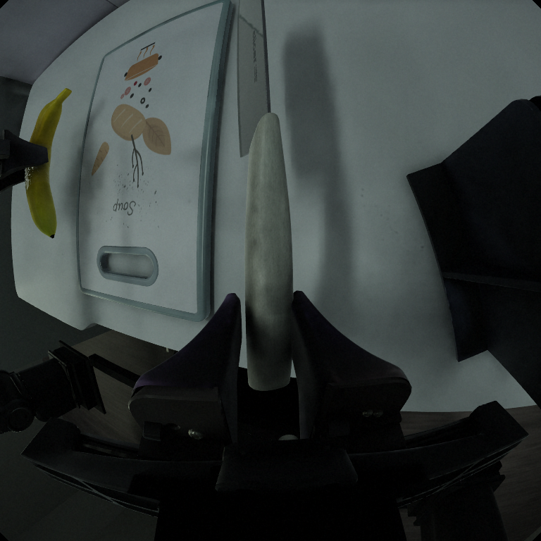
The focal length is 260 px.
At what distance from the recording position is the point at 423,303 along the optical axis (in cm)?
17.9

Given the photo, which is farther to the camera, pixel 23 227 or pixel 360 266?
pixel 23 227

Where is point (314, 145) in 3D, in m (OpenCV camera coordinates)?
(0.035, -0.100, 0.189)

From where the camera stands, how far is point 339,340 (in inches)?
3.04

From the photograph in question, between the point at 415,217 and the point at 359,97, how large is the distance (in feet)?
0.353

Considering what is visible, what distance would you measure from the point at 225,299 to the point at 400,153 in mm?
168

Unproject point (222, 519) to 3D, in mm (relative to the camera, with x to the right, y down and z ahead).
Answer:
(-8, 39, 27)

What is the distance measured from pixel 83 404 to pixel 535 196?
0.593 m

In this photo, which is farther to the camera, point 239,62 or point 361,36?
point 361,36

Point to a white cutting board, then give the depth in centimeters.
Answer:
[151, 106], 21.9 centimeters

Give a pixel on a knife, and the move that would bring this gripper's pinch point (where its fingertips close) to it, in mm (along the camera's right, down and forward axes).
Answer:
(272, 371), offset (2, 24, -16)

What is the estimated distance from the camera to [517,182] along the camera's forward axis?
7.4cm

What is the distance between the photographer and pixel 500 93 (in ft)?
0.409

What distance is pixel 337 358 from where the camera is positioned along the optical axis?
6.6 cm

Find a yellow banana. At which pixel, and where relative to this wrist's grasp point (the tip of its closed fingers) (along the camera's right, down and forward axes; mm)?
(45, 121), offset (-284, -208, 77)

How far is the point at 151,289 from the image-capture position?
247 millimetres

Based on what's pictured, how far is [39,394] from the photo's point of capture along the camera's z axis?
0.838ft

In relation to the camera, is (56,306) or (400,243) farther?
(56,306)

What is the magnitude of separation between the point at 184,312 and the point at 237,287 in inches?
2.36

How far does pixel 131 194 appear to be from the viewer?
0.241 meters
